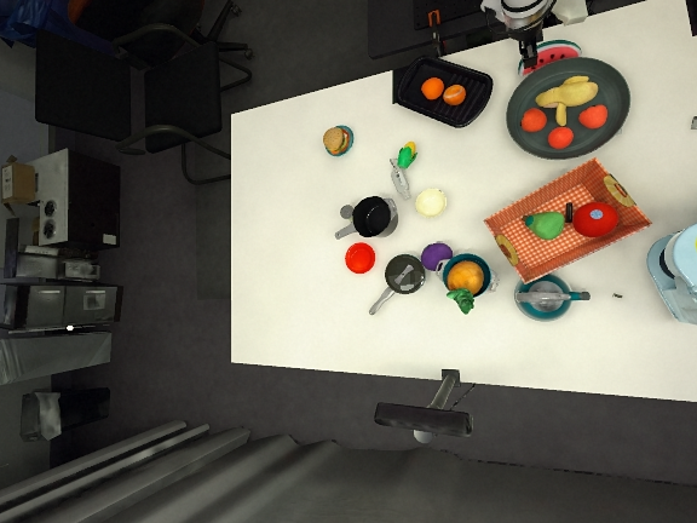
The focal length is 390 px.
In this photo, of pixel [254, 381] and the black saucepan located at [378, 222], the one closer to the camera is the black saucepan located at [378, 222].
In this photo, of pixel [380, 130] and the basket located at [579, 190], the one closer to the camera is the basket located at [579, 190].
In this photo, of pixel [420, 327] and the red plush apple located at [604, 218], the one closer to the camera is the red plush apple located at [604, 218].
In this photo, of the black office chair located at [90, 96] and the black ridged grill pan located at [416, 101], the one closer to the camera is the black ridged grill pan.
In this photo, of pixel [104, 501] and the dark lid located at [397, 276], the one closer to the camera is the dark lid located at [397, 276].
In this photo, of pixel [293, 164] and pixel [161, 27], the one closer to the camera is pixel [293, 164].
